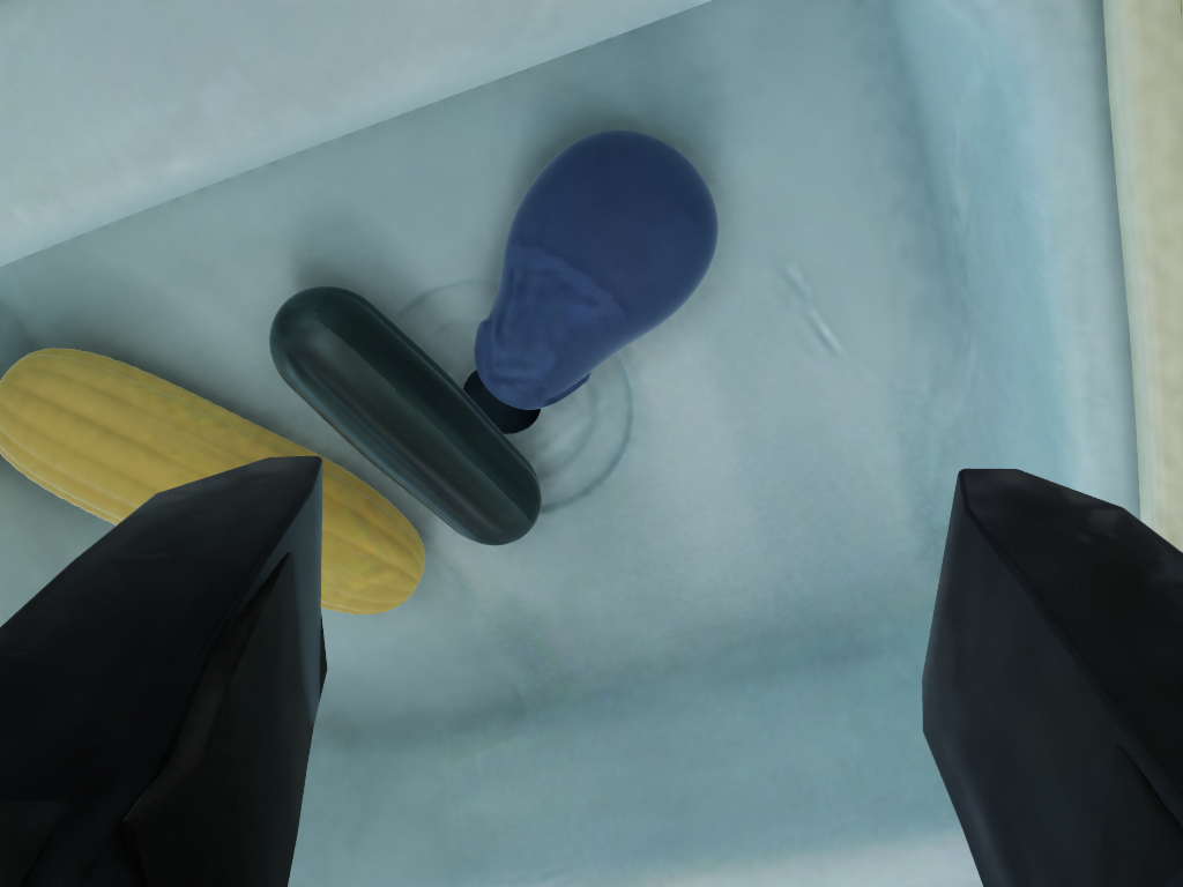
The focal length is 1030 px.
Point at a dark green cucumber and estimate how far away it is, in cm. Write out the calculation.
Position in the image: (357, 392)
Edges: (285, 302), (529, 531)
Span in the image = √((529 − 285)² + (531 − 302)²) = 335 px
True span ≈ 6.9 cm
Depth = focal length × true span / span in the image = 1030 × 6.9 / 335 = 21.2 cm
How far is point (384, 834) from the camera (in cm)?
26.9
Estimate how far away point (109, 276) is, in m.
0.217
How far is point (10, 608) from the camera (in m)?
0.215
